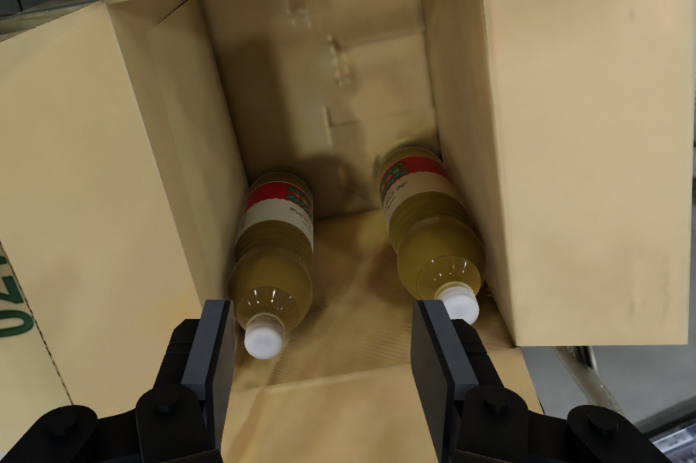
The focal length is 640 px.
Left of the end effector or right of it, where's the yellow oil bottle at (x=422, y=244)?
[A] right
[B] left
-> [A] right
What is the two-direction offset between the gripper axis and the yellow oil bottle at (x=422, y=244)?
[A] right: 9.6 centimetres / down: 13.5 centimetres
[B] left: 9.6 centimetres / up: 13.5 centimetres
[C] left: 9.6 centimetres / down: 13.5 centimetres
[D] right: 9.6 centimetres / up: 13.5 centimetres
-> [A] right: 9.6 centimetres / down: 13.5 centimetres
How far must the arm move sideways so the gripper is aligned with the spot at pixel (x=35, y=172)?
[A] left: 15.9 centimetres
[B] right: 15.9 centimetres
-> [A] left: 15.9 centimetres
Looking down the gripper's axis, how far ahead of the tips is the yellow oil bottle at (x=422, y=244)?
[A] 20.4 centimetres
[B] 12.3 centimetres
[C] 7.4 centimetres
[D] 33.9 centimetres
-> [D] 33.9 centimetres
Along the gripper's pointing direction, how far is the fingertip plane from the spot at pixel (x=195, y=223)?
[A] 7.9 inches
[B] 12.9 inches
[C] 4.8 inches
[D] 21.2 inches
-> [B] 12.9 inches
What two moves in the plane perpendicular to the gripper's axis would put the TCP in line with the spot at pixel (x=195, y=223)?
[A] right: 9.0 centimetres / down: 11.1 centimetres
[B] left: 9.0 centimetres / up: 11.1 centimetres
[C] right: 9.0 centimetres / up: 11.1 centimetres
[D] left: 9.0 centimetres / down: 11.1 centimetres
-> [D] left: 9.0 centimetres / down: 11.1 centimetres
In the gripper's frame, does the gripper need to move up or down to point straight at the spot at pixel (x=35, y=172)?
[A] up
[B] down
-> [B] down
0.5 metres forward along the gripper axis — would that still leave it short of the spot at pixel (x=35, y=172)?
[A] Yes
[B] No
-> [B] No
